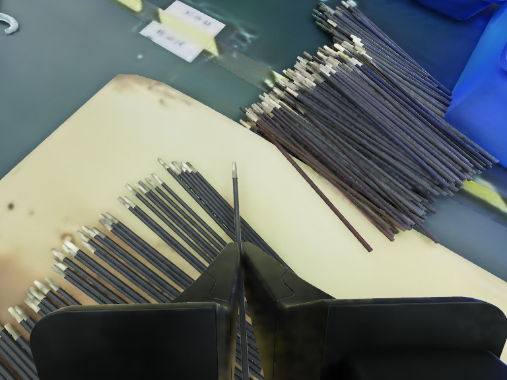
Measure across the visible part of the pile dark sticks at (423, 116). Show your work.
Actual size ≈ 13.4 cm
Endpoints: (353, 56), (485, 169)
Size in the image = sqrt((485 - 353)^2 + (169 - 56)^2) = 174 px
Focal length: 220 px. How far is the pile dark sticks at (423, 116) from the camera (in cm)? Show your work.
Distance = focal length * actual size / size in the image = 220 * 13.4 / 174 = 16.9 cm
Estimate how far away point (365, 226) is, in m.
0.148
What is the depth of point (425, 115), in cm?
17.7
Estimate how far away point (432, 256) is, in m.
0.144
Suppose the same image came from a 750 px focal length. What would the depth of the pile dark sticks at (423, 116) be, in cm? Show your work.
Distance = focal length * actual size / size in the image = 750 * 13.4 / 174 = 57.8 cm
